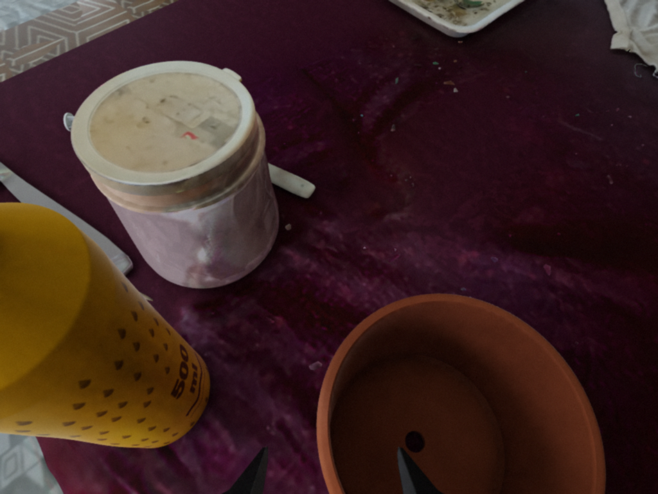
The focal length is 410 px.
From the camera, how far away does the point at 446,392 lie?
0.26 metres

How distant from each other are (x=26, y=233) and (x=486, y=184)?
0.33 meters

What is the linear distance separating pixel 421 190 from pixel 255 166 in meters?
0.17

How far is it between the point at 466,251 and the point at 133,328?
0.25m

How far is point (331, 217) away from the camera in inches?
13.19

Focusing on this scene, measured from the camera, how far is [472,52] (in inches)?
17.43

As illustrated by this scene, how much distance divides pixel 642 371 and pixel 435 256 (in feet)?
0.51

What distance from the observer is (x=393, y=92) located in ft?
1.34

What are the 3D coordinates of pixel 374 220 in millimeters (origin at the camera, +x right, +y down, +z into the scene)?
(37, -21, 334)

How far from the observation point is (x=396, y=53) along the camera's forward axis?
0.44 metres

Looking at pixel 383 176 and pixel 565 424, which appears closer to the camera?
pixel 565 424

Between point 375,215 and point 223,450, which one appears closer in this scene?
point 223,450

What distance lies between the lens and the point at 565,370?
182mm

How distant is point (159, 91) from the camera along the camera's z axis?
0.24 m

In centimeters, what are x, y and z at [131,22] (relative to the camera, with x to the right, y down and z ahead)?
(-22.0, -25.0, 45.7)

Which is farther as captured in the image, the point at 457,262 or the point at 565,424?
the point at 457,262

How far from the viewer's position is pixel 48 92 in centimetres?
40.0
